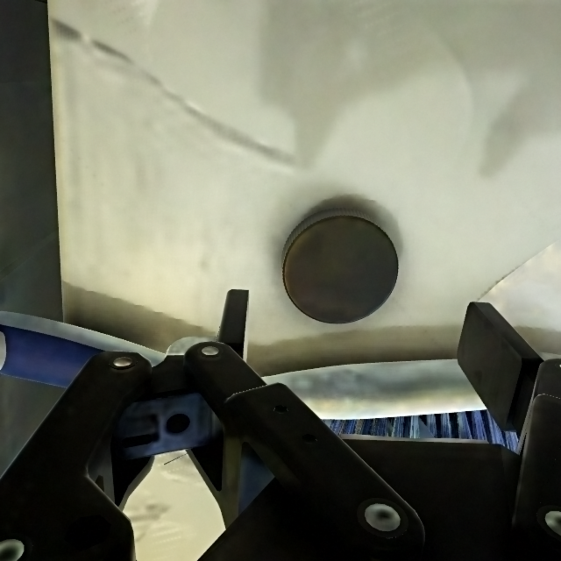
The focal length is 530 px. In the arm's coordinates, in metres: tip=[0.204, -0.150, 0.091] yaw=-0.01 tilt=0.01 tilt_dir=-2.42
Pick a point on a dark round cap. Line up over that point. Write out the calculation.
Dark round cap: at (334, 264)
Spot straight below the gripper: (335, 256)
Gap right in the picture: about 0.000 m
Gap up in the picture: about -0.003 m
Picture right, in the arm's axes = (cos(yaw), sin(yaw)) = (cos(-0.01), sin(-0.01)) = (1.000, -0.010)
Picture up, in the arm's axes = (-sin(yaw), cos(yaw)) = (0.010, 1.000)
Move = gap right * picture right + gap up * picture up = 0.000 * (1.000, -0.010) + (-0.003) * (0.010, 1.000) = (0.000, -0.003) m
New position = tip + move = (0.204, -0.150) + (0.000, -0.003) = (0.204, -0.153) m
Distance to move = sqrt(0.000^2 + (-0.003)^2) = 0.003 m
Already lined up (within 0.02 m)? 0.003 < 0.02, so yes
